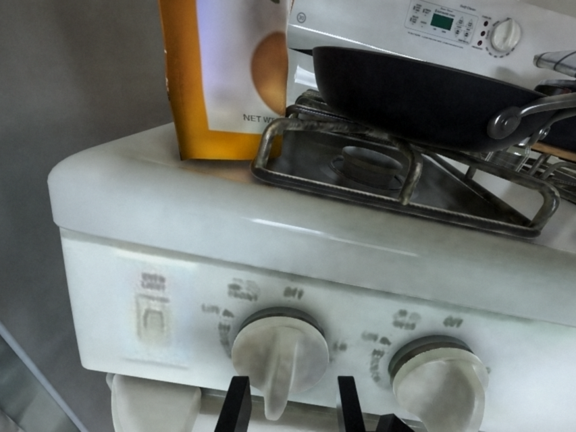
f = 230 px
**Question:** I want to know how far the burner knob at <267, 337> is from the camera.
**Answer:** 11.3 cm

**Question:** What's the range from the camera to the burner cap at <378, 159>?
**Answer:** 22.3 cm

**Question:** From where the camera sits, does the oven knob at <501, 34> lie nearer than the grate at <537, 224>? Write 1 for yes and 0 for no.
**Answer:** 0

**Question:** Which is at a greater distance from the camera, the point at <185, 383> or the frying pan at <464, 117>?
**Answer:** the point at <185, 383>

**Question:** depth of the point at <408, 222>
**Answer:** 11.1 cm

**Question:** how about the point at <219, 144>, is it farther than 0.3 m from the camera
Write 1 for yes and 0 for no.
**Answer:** 0

